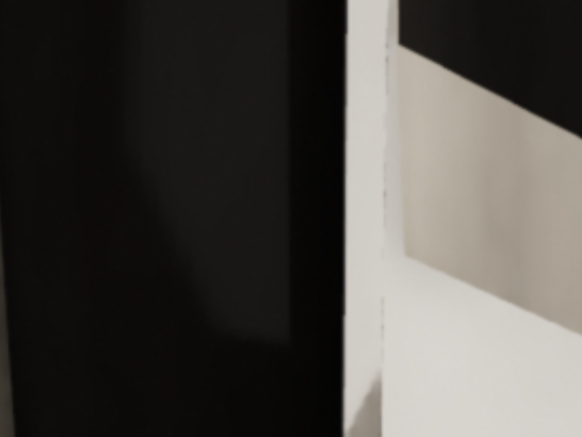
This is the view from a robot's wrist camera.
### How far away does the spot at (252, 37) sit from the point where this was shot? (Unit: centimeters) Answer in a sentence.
In camera coordinates, the spot at (252, 37) has a depth of 10.1 cm.

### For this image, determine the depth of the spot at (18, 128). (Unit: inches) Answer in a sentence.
From where the picture was taken, the spot at (18, 128) is about 4.8 in away.

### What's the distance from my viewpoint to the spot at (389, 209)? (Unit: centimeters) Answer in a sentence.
Seen from the camera, the spot at (389, 209) lies at a depth of 15.2 cm.

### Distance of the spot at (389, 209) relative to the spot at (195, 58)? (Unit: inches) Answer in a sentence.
The direct distance between the spot at (195, 58) and the spot at (389, 209) works out to 2.4 in.

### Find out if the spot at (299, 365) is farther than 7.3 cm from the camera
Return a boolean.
true

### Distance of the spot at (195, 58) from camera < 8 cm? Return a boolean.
false

